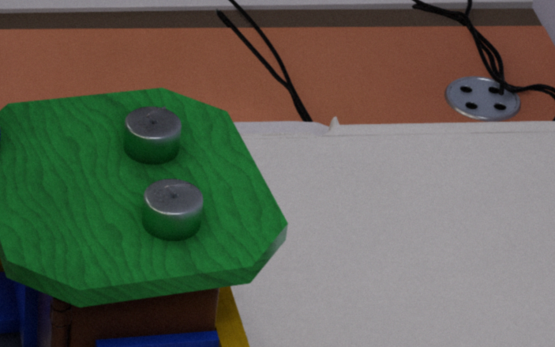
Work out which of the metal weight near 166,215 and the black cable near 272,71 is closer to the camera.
The metal weight
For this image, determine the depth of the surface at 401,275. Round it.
Approx. 3 ft
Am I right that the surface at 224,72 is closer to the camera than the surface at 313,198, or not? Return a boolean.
False
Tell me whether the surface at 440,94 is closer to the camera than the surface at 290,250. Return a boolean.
False
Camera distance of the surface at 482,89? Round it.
Approx. 5 ft
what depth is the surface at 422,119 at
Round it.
Approx. 5 ft
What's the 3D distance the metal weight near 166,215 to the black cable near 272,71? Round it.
Approx. 3 ft
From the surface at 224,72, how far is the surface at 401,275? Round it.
Approx. 2 ft
